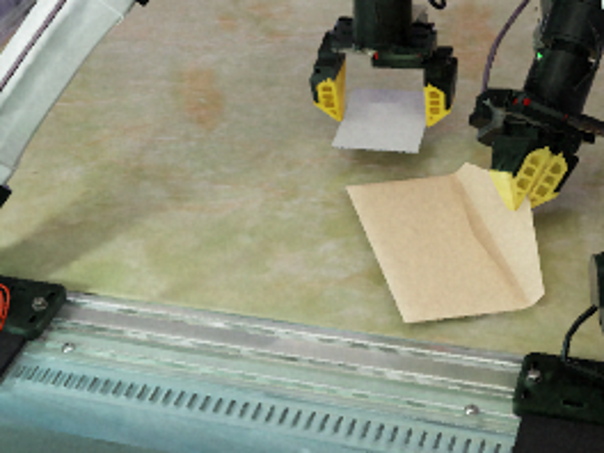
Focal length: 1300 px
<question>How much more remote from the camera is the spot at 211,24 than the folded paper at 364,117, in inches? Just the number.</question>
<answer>11.4</answer>
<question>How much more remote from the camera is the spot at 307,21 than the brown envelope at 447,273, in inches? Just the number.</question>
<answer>18.1</answer>
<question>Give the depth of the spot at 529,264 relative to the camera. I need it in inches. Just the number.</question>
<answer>44.8</answer>
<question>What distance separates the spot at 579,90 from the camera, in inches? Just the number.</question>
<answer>45.8</answer>
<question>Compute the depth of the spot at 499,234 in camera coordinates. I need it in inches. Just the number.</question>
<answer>46.9</answer>
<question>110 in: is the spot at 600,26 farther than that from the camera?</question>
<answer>no</answer>
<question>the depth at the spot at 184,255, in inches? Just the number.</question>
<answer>47.8</answer>
